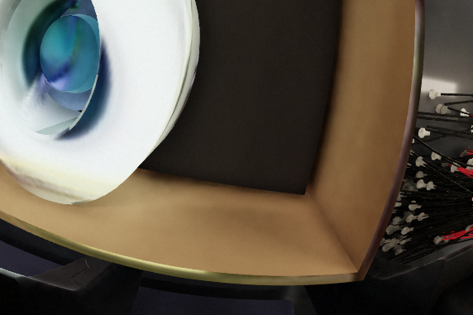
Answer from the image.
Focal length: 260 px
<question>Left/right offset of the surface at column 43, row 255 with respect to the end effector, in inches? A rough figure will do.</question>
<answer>4 left</answer>
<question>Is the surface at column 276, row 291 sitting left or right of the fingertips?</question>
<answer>right</answer>
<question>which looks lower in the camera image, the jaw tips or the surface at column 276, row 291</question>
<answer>the surface at column 276, row 291</answer>
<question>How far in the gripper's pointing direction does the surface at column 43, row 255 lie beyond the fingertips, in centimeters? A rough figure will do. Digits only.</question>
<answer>3</answer>
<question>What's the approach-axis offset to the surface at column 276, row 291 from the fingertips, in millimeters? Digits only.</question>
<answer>9</answer>
